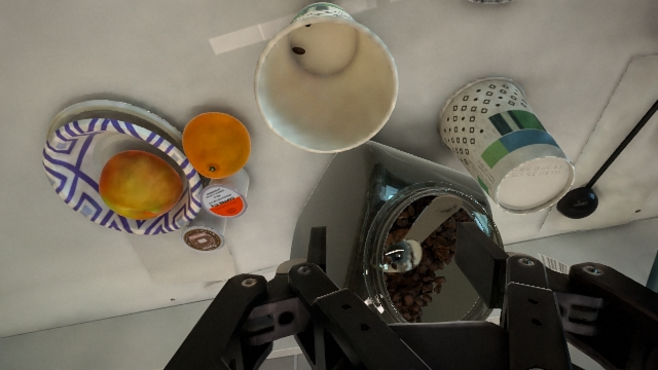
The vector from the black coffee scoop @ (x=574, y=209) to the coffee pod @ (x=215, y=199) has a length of 42.5 cm.
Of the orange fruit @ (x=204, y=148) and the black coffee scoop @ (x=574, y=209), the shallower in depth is the orange fruit.
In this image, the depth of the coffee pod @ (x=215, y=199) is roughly 35.1 cm.
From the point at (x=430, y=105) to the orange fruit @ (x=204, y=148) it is 22.3 cm.
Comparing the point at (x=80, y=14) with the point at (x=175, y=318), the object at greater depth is the point at (x=175, y=318).
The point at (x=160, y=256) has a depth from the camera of 47.2 cm.
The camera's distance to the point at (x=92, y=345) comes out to 53.8 cm.
